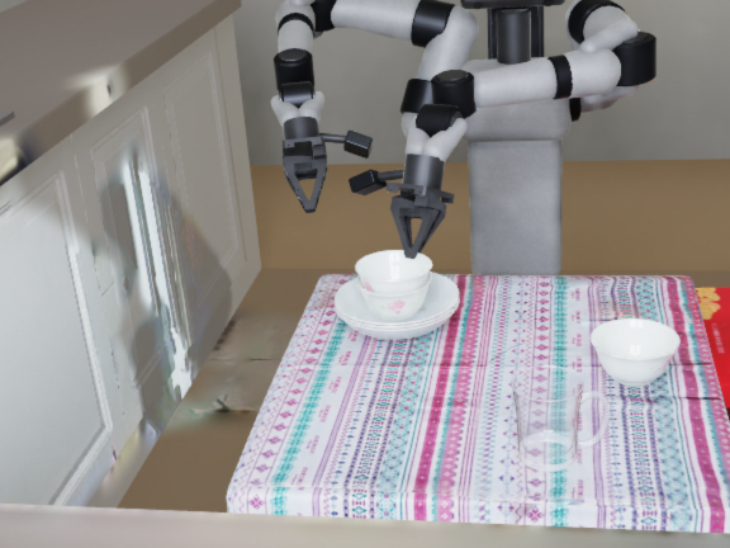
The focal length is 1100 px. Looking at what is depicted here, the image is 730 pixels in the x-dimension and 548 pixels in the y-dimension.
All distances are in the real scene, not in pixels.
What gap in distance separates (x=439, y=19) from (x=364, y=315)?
0.672 metres

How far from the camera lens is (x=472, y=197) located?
2.054 metres

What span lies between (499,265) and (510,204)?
0.125 meters

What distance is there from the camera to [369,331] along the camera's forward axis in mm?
1506

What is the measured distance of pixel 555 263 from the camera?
2078 millimetres

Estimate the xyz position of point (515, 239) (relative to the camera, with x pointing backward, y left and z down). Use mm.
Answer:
(-2067, -281, -65)

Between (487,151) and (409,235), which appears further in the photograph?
(487,151)

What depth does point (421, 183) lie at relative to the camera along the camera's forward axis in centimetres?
155.2

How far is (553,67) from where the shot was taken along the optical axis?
162.5 cm

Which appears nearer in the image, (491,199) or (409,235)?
(409,235)

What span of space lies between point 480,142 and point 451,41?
7.45 inches

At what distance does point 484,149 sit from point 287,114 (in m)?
0.435

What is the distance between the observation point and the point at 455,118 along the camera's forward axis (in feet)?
5.188

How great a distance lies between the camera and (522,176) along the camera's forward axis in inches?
79.32

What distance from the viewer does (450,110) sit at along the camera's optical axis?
1575 millimetres

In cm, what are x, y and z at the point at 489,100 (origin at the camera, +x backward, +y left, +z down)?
(-162.2, -18.3, -25.4)

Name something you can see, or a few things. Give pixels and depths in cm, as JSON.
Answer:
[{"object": "white deep plate", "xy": [385, 334], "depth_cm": 150.0}, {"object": "white bowl", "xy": [401, 275], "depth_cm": 158.7}, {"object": "clear mug", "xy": [546, 390], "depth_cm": 125.3}]

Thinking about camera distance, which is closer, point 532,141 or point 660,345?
point 660,345
